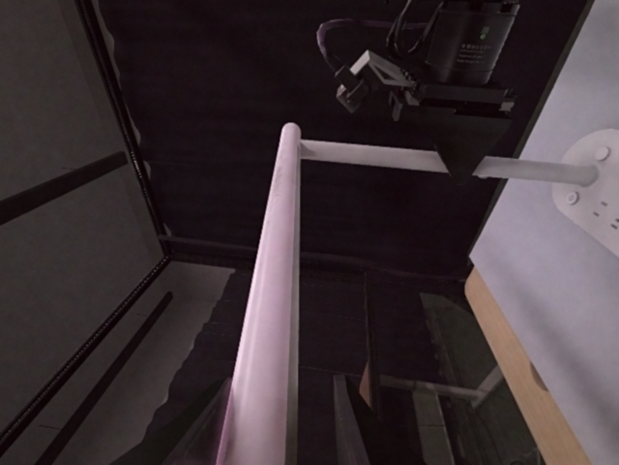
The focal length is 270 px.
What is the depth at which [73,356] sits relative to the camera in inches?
43.66

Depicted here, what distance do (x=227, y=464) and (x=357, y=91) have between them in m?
0.272

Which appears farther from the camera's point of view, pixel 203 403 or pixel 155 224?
pixel 155 224

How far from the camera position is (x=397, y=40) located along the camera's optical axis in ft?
0.695

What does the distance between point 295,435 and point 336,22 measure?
0.325m

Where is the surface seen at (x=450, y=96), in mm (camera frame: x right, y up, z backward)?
(121, 117, -230)

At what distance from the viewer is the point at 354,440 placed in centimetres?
6.6

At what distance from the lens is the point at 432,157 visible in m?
0.296

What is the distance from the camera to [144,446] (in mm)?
65

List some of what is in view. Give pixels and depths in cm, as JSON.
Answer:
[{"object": "long cylindrical rod", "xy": [247, 428], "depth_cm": 8.0}]

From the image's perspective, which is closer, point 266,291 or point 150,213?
point 266,291

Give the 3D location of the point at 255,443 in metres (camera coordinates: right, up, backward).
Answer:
(-0.015, -0.061, -0.077)

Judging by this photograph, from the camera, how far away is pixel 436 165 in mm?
298

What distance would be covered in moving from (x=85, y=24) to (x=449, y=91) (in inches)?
55.06

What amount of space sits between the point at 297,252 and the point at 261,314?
50 millimetres

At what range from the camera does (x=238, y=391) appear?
9.0 cm

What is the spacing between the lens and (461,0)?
21.2cm

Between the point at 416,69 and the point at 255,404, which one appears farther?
the point at 416,69
